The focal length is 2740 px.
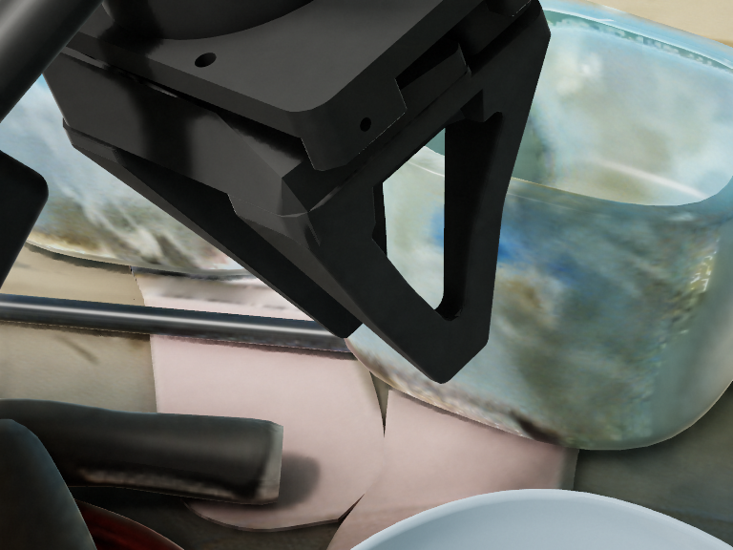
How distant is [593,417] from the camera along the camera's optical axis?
26.19 inches

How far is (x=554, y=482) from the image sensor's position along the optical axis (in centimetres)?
66.5

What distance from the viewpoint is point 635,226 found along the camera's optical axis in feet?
2.08

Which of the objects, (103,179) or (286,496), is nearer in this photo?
(286,496)

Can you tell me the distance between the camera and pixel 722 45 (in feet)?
2.32

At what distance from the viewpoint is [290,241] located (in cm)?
48.6

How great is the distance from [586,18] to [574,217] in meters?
0.10

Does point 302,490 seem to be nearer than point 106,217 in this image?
Yes

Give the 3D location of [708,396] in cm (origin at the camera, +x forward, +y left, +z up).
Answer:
(68.3, -8.5, -3.0)

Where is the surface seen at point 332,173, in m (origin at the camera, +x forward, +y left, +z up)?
(0.479, 0.006, 0.018)

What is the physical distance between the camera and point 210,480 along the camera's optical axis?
653 mm

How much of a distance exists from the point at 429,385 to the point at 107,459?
3.25 inches

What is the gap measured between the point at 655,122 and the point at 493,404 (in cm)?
10.4

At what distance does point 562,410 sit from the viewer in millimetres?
664

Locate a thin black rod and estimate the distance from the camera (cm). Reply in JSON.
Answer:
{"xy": [256, 327], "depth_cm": 70.6}

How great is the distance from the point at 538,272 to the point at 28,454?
127 mm

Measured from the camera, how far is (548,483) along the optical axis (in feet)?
2.18

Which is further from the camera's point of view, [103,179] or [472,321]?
[103,179]
